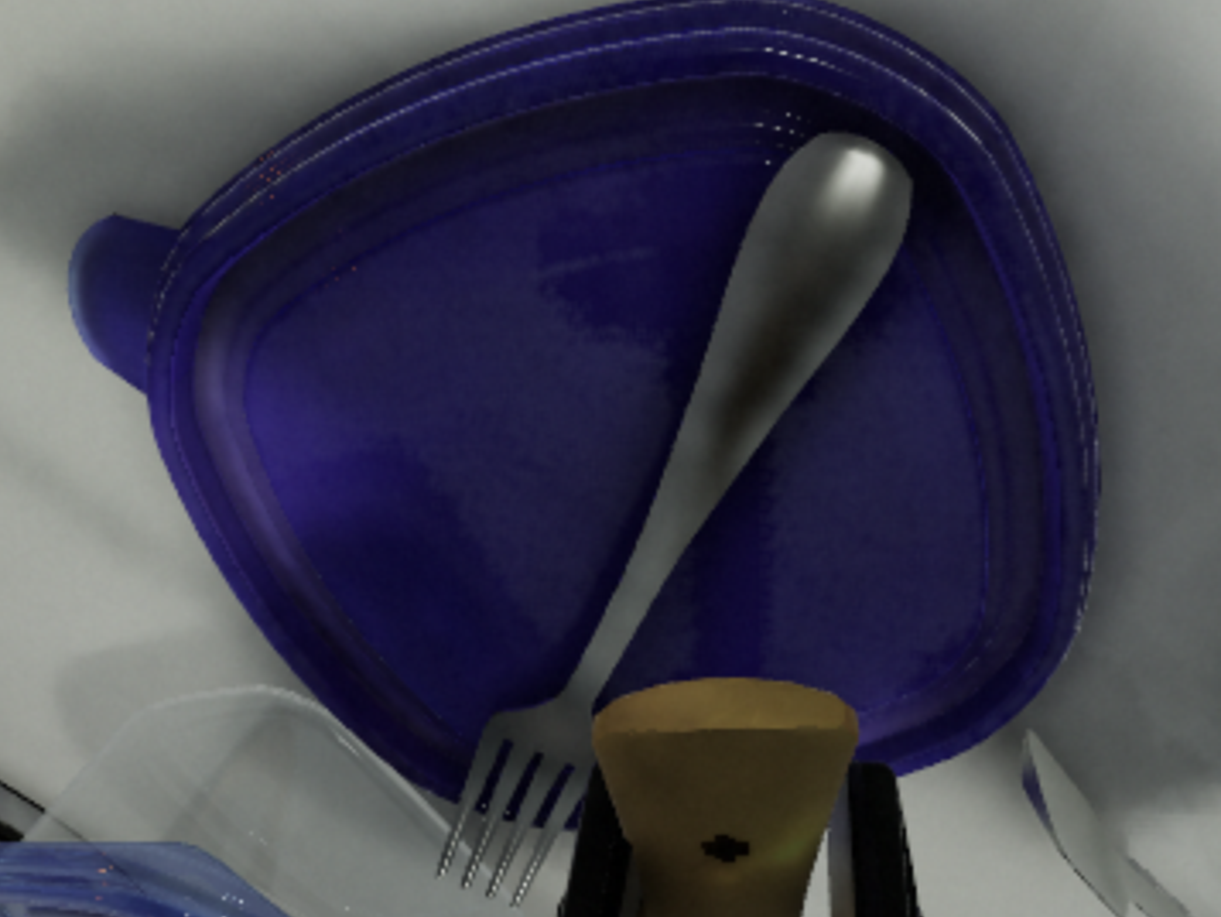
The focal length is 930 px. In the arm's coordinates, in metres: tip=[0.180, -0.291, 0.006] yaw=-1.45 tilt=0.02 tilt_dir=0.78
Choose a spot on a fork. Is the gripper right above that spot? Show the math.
Fork: at (781, 278)
Spot straight below the gripper: (729, 520)
Gap right in the image ≈ 0.008 m
Gap up in the image ≈ 0.048 m
Image right, in the arm's axes = (cos(yaw), sin(yaw)) = (cos(-1.45), sin(-1.45)) = (0.121, -0.993)
Image up, in the arm's axes = (-sin(yaw), cos(yaw)) = (0.993, 0.121)
Move = gap right × image right + gap up × image up = 0.008 × (0.121, -0.993) + 0.048 × (0.993, 0.121) = (0.049, -0.002) m
New position = tip + move = (0.180, -0.291) + (0.049, -0.002) = (0.229, -0.293) m
Length of the move = √(0.049² + (-0.002)²) = 0.049 m
Lined up (within 0.02 m)? 0.049 ≥ 0.02, so no
